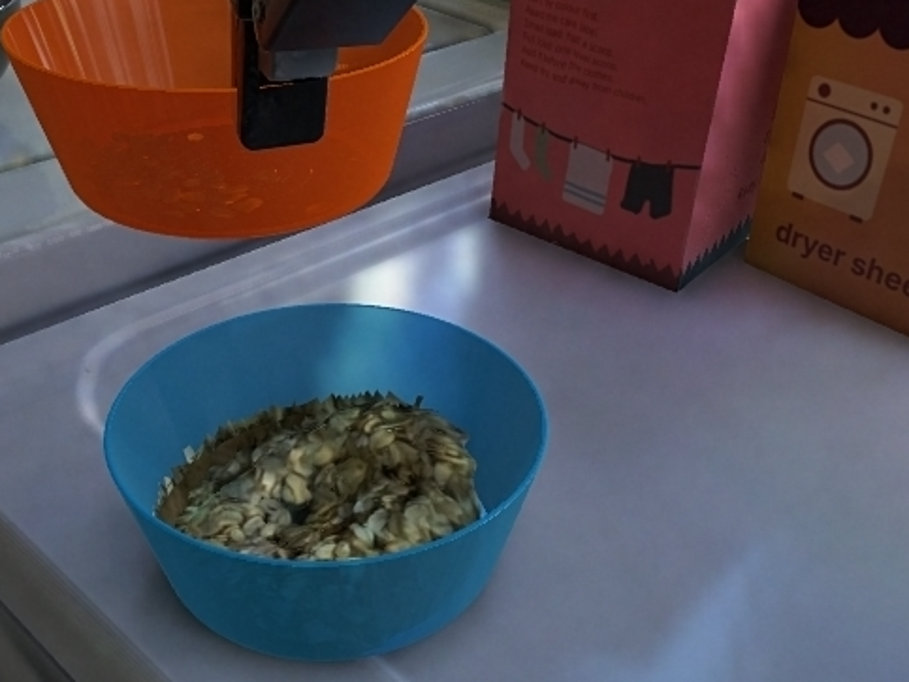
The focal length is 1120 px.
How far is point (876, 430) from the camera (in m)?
0.396
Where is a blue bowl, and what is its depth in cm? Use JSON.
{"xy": [305, 628], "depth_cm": 27.6}
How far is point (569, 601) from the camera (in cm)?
31.8
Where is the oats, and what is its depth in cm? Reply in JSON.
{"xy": [337, 421], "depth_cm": 35.6}
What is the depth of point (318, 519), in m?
0.330
